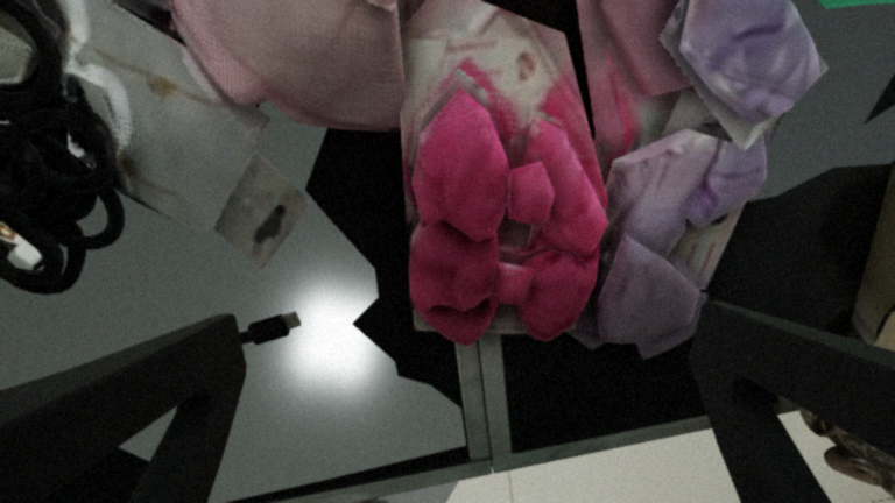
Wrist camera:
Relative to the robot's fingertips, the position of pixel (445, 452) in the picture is lower.
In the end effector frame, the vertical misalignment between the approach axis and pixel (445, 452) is 14.0 centimetres down.
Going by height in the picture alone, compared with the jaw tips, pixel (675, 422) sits lower.
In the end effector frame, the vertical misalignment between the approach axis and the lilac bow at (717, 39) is 4.6 centimetres up.
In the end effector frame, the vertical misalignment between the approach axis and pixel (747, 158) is 0.4 centimetres up.
